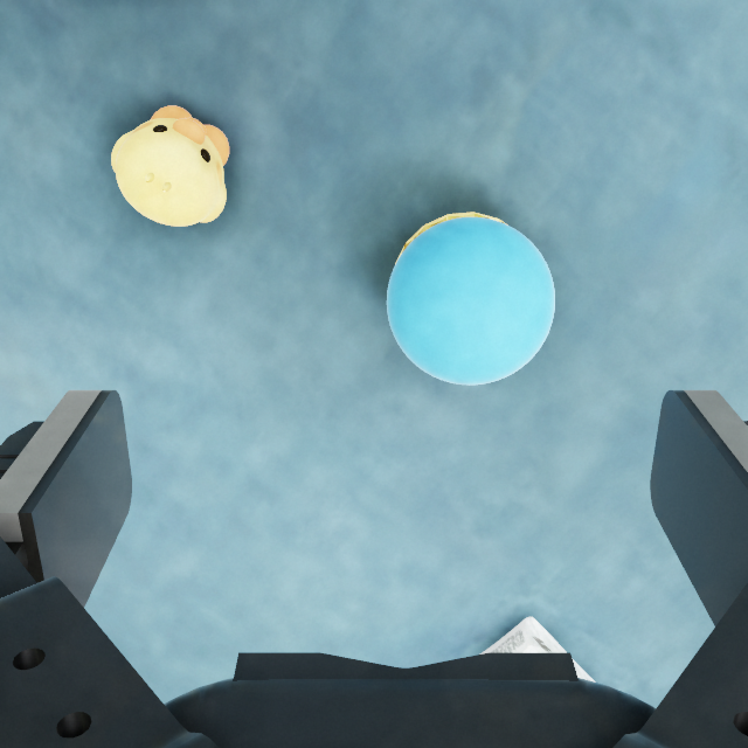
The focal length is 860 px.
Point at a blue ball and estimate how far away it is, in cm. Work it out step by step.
Location: (487, 304)
Edge pixels: (411, 360), (530, 241)
Span in the image = sqrt((530 - 411)^2 + (360 - 241)^2) = 168 px
Actual span ≈ 4.8 cm
Distance = focal length * actual span / span in the image = 860 * 4.8 / 168 = 24.6 cm
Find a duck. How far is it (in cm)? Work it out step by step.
Location: (185, 193)
Edge pixels: (166, 225), (172, 105)
Span in the image = sqrt((172 - 166)^2 + (225 - 105)^2) = 120 px
Actual span ≈ 3.7 cm
Distance = focal length * actual span / span in the image = 860 * 3.7 / 120 = 26.5 cm
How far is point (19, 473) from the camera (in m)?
0.108
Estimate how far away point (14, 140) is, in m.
0.272
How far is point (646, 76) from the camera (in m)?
0.263
